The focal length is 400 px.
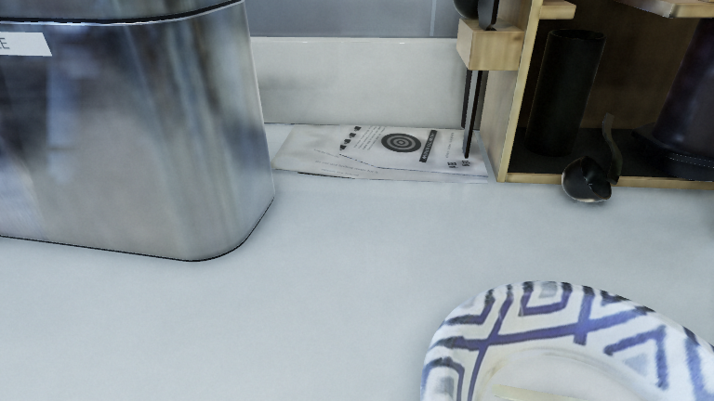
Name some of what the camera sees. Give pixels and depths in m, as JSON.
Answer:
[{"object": "flat printed paper", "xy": [318, 147], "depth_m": 0.449}, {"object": "black scoop", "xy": [581, 173], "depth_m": 0.331}, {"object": "paper leaflets", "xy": [445, 148], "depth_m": 0.437}, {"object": "dark utensil", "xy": [476, 85], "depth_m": 0.348}]

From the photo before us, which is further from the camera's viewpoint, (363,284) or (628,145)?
(628,145)

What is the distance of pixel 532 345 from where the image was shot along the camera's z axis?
0.723ft

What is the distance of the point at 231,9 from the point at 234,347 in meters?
0.212

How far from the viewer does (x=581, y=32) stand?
372 mm

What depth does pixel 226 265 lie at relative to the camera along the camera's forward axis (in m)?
0.291

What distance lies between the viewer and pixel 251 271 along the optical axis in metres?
0.285

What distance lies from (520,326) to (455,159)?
22.9cm

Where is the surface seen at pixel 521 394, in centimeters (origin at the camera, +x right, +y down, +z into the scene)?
(8.2, 9.7, 19.8)

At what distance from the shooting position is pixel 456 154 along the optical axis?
1.395ft

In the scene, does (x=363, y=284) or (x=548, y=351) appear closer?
(x=548, y=351)

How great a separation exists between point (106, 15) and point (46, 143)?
10.8 cm

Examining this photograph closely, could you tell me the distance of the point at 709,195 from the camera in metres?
0.357

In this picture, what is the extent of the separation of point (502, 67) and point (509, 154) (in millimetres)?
79

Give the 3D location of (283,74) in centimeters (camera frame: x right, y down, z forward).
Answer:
(-8.8, -15.0, 47.3)

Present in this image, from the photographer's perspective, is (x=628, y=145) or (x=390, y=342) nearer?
(x=390, y=342)

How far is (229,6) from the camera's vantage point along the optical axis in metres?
0.254

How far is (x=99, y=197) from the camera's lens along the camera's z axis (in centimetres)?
27.4
